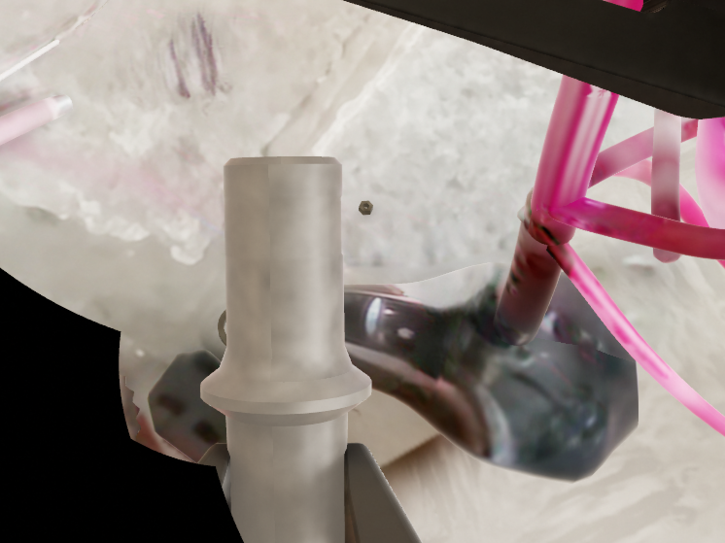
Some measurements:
The front-to-back separation from the spot at pixel (x=601, y=133) back to the spot at pixel (x=653, y=376) is 3.8 inches.
Looking at the spot at pixel (x=425, y=368) and the spot at pixel (x=293, y=309), what sits nearer the lens is the spot at pixel (x=293, y=309).
From the camera's viewpoint, the farther of the spot at pixel (x=433, y=312) and the spot at pixel (x=256, y=343) is the spot at pixel (x=433, y=312).
A string stretched from the spot at pixel (x=653, y=376) to the spot at pixel (x=483, y=444) would measure 4.7 inches.
Taking depth into account, the spot at pixel (x=256, y=343) and the spot at pixel (x=601, y=133) are 12.4 inches apart.
From the viewpoint of this photo, the spot at pixel (x=483, y=444) is 22.1 inches away.
